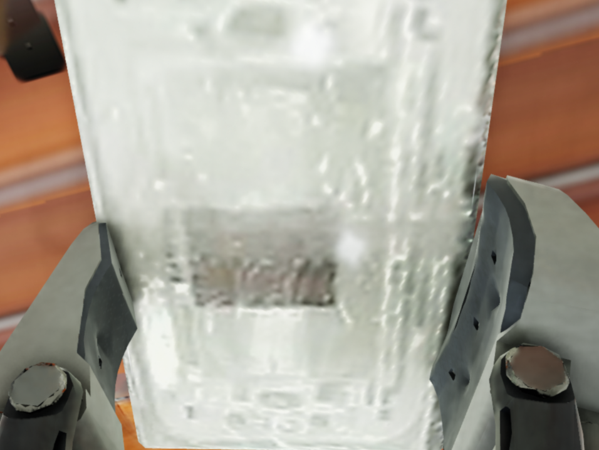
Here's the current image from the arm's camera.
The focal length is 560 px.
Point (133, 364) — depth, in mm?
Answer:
134 mm
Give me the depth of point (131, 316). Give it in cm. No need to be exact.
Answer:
12 cm
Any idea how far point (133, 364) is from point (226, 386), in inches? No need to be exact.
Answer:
1 in
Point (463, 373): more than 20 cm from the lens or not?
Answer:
Nope
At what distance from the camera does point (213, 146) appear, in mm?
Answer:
107 mm
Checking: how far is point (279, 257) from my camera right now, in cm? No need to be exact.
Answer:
12 cm
